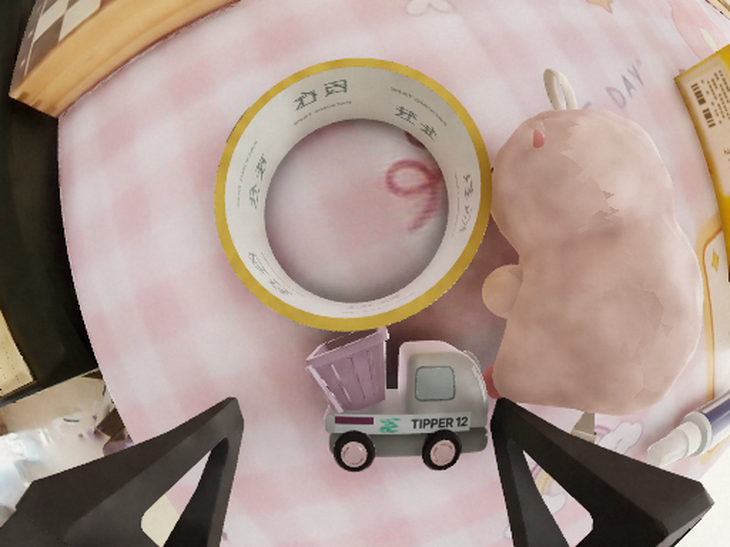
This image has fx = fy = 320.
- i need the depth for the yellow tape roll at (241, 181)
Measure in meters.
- 0.101m
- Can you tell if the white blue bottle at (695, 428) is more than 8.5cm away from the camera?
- Yes
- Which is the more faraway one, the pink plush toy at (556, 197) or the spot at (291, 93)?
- The spot at (291, 93)
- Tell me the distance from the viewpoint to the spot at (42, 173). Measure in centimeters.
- 12.6cm
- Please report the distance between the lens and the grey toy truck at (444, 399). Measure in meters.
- 0.094m
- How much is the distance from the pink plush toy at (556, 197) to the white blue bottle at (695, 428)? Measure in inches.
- 7.8in
